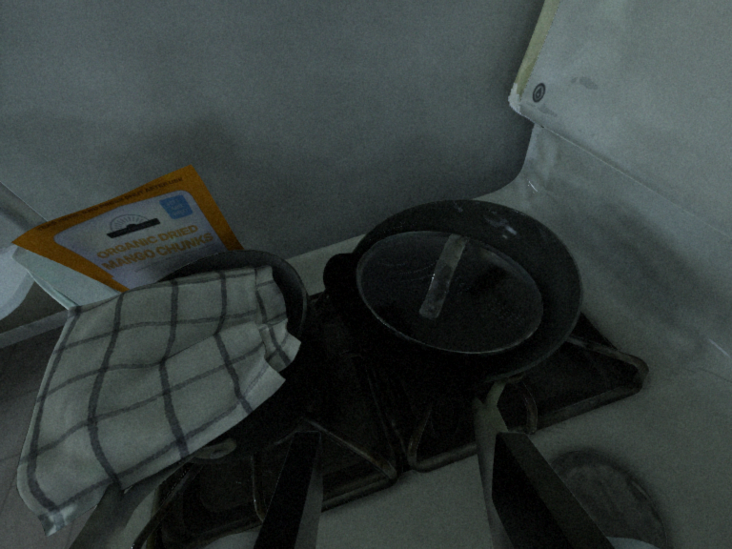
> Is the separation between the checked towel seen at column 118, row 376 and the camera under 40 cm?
yes
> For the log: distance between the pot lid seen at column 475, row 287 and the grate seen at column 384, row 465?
about 16.1 cm
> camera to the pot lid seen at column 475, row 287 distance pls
about 28.0 cm
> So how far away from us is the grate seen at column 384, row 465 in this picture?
about 24.3 cm
